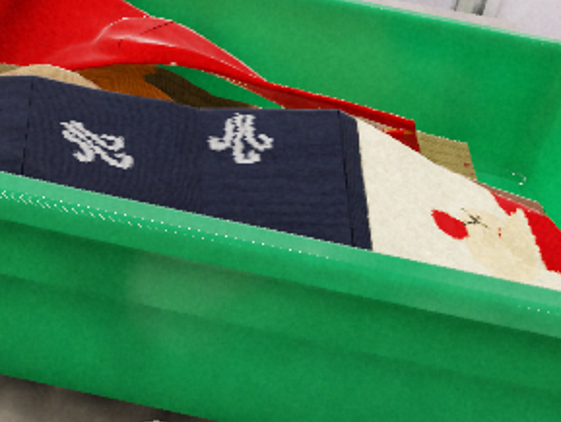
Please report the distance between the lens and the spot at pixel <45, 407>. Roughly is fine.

10 inches

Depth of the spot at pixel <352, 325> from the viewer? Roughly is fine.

10 inches

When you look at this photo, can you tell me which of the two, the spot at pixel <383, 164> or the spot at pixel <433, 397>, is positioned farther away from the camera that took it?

the spot at pixel <383, 164>

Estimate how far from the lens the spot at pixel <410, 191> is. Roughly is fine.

13 inches

